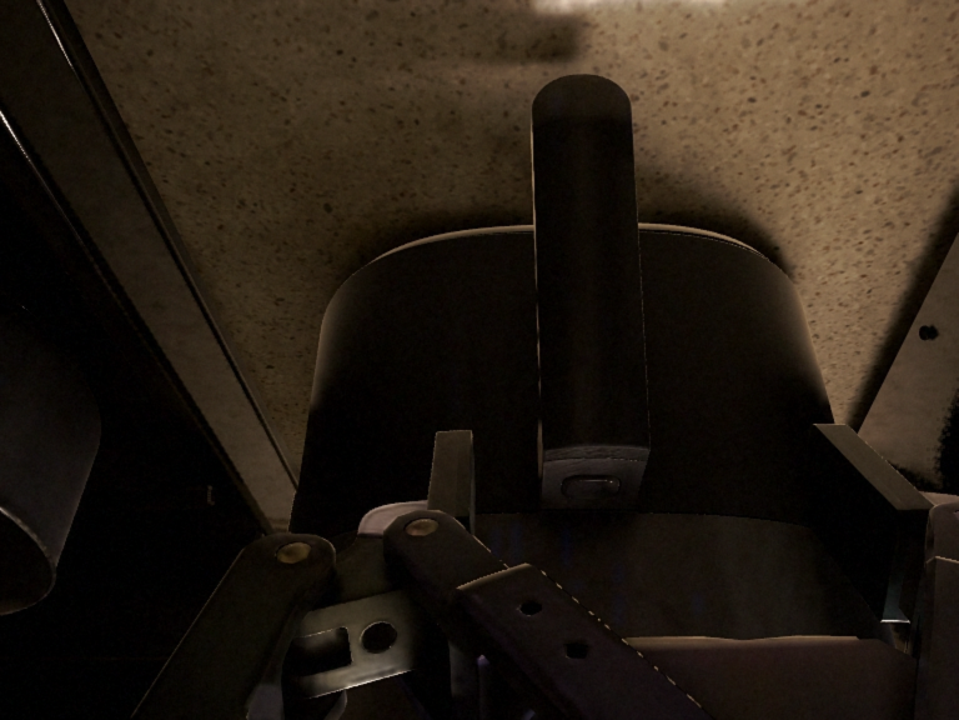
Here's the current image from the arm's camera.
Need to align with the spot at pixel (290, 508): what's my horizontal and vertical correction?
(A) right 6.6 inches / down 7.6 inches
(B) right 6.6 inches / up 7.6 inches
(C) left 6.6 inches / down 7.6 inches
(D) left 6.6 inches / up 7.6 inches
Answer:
C
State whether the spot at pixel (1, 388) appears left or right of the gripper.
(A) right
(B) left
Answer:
B
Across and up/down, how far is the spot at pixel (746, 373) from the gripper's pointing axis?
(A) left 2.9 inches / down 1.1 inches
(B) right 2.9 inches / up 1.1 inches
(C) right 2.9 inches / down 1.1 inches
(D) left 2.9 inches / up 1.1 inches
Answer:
C
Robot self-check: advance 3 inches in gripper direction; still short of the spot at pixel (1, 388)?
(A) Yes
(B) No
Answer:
A
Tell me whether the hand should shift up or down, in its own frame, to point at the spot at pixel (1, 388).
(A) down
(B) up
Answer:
A
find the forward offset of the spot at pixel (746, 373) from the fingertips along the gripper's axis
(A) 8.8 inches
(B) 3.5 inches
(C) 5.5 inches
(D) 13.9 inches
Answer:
C
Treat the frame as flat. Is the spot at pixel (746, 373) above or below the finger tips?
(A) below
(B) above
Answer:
B
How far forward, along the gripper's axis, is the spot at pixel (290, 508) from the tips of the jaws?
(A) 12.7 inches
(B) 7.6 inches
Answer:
A
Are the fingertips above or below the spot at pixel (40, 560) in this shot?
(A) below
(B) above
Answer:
B
